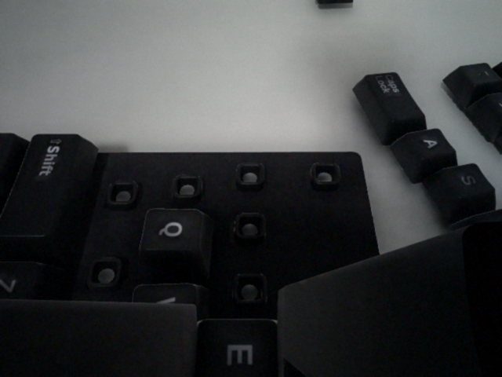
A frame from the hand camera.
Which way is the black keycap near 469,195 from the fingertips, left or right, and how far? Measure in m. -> 0.071 m right
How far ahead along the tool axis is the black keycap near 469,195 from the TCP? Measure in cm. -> 7.0 cm
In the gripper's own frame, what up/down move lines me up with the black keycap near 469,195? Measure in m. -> 0.015 m up
